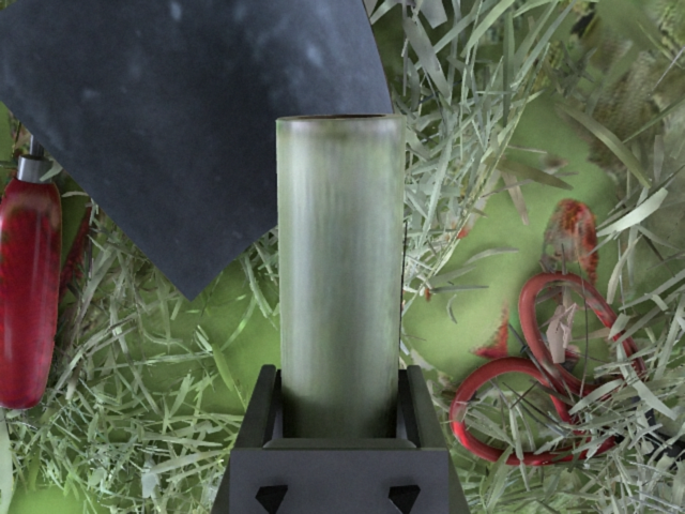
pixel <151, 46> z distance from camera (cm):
23.5
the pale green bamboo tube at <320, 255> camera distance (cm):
16.0
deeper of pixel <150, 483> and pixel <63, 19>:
pixel <150, 483>
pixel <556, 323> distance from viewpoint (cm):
28.5
